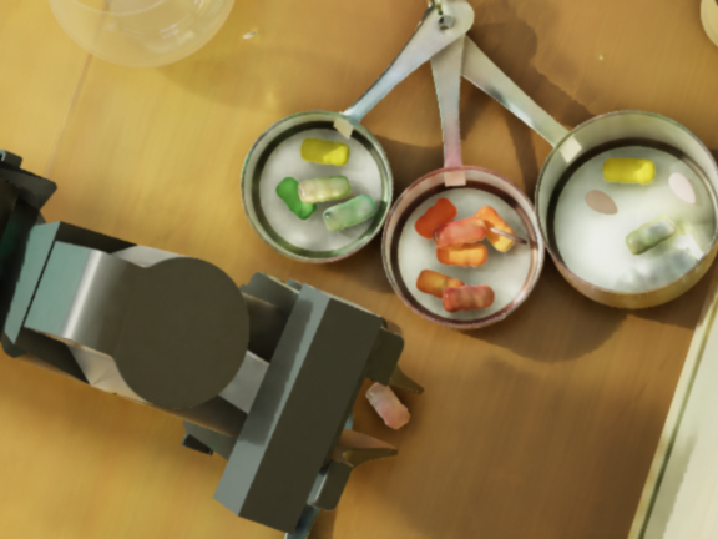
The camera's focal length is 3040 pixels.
Along the viewing direction, how far away is the pink jelly sweet at <385, 409>? Measure in meters. -> 1.36 m
distance from the surface at <577, 447> to the green jelly sweet at <338, 215>? Measure in meters. -> 0.15 m
how far away is the green jelly sweet at <338, 215> from the camera in this shot
Measure in meters. -> 1.37 m
Find out if the surface at <313, 202> is farther than 2 m from the camera
True or false? -> false
Now determine: the surface at <207, 366> or the surface at <484, 391>, which is farther from the camera? -> the surface at <484, 391>
Distance of the surface at <577, 447> from the lens? Measure in meters. -> 1.36 m
Work out how far the red jelly sweet at <449, 211> is from the camera's viewpoint. Measure in meters. -> 1.37 m
Looking at this photo, what's the depth of the surface at <678, 125>? Measure in meters. -> 1.33 m
